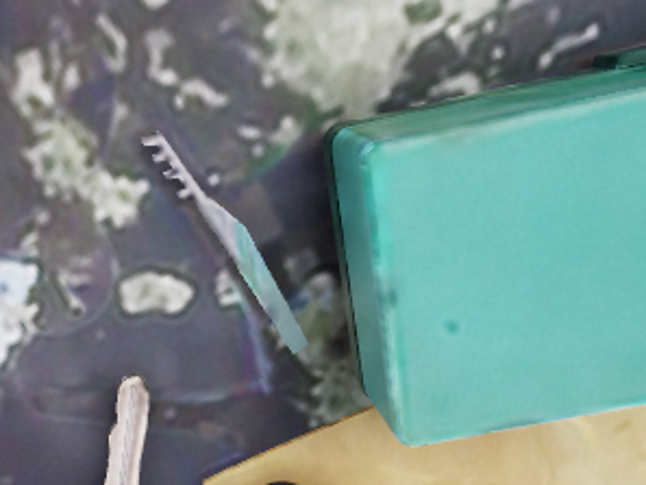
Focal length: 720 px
(1) What's the camera depth reading for the flat comb pick @ [277, 305] in cm? Answer in JSON.
Solution: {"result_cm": 17.9}
(2) Is pixel [166, 140] at less than 20 centimeters from the camera? Answer in JSON.
Solution: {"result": true}
(3) How much deeper does pixel [159, 466] sit in the image than pixel [48, 105] in cm? Answer in JSON.
Solution: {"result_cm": 2.9}
(4) I'm wondering how far pixel [159, 466] is from the flat comb pick @ [277, 305]. [cm] Answer in JSON.
Solution: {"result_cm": 5.5}
(5) camera to pixel [318, 103] distance pls
[cm] Answer in JSON.
Solution: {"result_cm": 17.1}
(6) What's the depth of pixel [383, 479] in this frame in cm? Answer in JSON.
Solution: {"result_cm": 20.1}
(7) Please estimate how far pixel [629, 364] lies from pixel [166, 140]. [cm] Answer in JSON.
Solution: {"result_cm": 10.8}
(8) If you stretched a string from pixel [318, 103] straight to pixel [383, 479], how long would it be in cm? Answer in JSON.
Solution: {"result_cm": 10.1}
